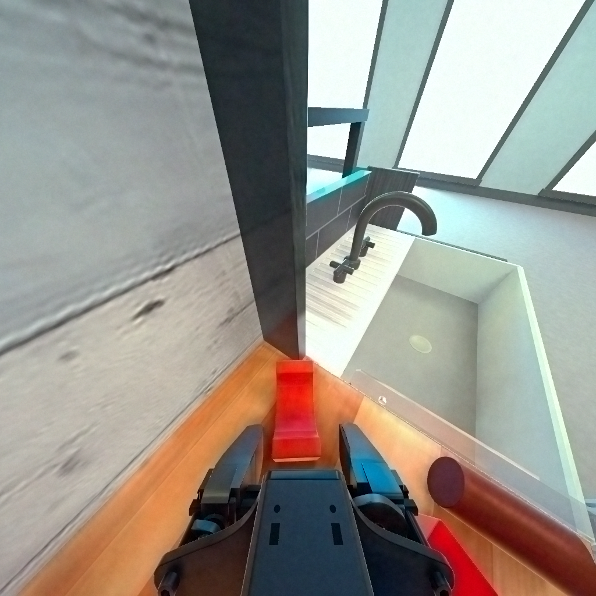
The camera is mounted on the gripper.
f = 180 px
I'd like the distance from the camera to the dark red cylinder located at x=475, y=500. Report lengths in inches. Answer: Maybe 3.9 in.
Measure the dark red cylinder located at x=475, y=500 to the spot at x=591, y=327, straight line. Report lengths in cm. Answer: Roughly 154.3 cm in a straight line.
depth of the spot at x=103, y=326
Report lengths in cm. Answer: 7.4 cm or so.
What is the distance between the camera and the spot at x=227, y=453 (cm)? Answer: About 9.9 cm from the camera.
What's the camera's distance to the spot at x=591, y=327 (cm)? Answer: The depth is 89.4 cm.
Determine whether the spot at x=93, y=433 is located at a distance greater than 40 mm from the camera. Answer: Yep
